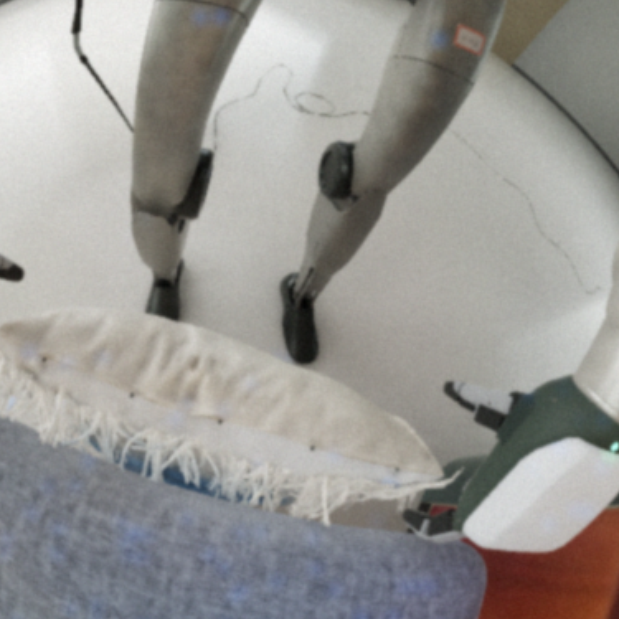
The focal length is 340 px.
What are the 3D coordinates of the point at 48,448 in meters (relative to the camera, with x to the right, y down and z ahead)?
(-0.194, 0.095, 0.185)

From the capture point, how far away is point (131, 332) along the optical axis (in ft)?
0.873

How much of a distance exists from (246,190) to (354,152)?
0.499 metres

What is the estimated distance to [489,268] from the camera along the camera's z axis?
1.047 meters

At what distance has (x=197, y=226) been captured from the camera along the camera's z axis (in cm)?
76.5

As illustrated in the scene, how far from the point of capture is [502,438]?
158mm

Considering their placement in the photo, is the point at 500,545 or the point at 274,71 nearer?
the point at 500,545

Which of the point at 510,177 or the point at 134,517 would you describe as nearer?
the point at 134,517

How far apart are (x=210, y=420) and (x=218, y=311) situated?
1.489 ft

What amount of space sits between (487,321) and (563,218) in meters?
1.237

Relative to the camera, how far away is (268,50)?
1279mm

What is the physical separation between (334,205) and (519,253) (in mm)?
1042

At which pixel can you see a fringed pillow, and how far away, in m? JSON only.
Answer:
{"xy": [182, 433], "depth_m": 0.254}

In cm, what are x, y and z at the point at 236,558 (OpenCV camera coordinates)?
(-4.9, 15.7, 17.3)

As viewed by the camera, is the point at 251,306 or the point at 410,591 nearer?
the point at 410,591

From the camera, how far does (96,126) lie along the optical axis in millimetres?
812

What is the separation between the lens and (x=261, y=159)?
0.924 meters

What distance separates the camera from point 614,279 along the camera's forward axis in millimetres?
127
